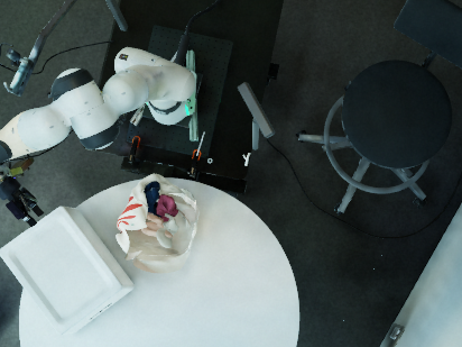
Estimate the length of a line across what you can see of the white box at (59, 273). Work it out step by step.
Actual span: about 30.2 cm
Edges: (30, 296), (102, 242)
Span in pixels = sqrt((102 - 30)^2 + (296 - 242)^2) = 90 px
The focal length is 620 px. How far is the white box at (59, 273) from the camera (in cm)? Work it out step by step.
Depth = focal length * actual span / span in pixels = 620 * 30.2 / 90 = 208.0 cm
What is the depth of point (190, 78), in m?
1.861
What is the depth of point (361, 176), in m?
2.914
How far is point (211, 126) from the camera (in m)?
2.263
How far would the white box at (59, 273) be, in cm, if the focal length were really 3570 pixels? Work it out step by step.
Depth = focal length * actual span / span in pixels = 3570 * 30.2 / 90 = 1197.9 cm
